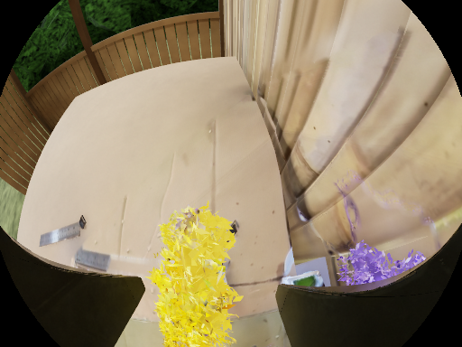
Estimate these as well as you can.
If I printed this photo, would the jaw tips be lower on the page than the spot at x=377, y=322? no
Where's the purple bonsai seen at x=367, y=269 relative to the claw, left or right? right
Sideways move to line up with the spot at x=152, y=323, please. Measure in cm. left 12.0
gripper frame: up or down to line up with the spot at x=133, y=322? down
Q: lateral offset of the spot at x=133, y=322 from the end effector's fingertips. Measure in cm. left 16.0
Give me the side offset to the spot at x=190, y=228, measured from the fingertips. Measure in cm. left 0.6
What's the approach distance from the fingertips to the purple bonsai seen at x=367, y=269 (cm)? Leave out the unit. 0.7
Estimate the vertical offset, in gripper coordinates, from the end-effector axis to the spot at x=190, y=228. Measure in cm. up 3.3
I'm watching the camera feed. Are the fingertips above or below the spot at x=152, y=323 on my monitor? above
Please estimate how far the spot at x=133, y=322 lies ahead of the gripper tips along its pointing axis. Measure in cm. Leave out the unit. 6.3
